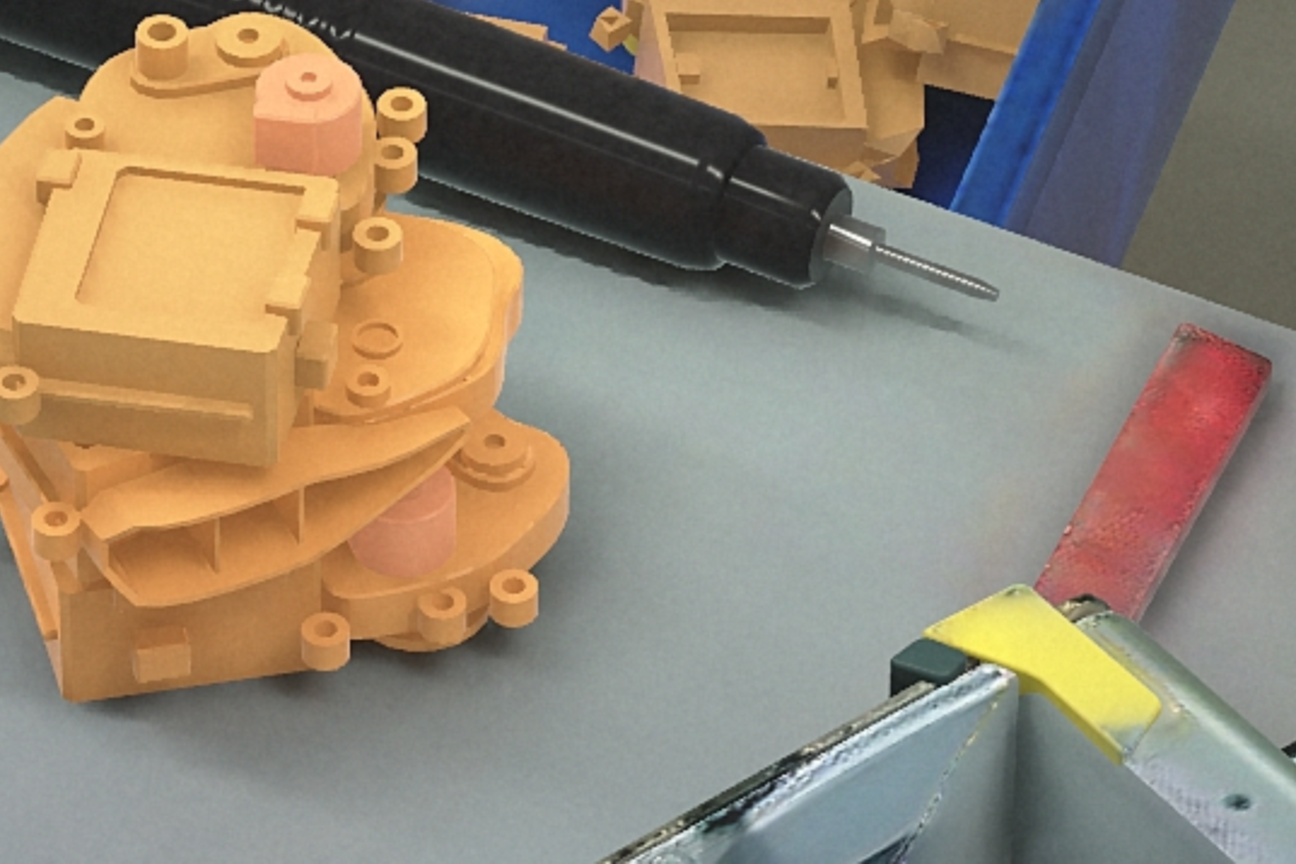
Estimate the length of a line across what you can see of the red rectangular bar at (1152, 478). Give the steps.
Actual span ~ 2.0 cm
Edges: (1108, 454), (1202, 506)
Apparent span = sqrt((1202 - 1108)**2 + (506 - 454)**2) = 107 px
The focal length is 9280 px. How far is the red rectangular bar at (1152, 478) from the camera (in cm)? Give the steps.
Distance from the camera = focal length * actual span / apparent span = 9280 * 2.0 / 107 = 173.5 cm
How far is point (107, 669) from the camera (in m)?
1.621
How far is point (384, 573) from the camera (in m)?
1.623
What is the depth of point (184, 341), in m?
1.570
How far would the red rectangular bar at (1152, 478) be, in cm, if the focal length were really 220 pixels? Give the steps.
Distance from the camera = focal length * actual span / apparent span = 220 * 2.0 / 107 = 4.1 cm
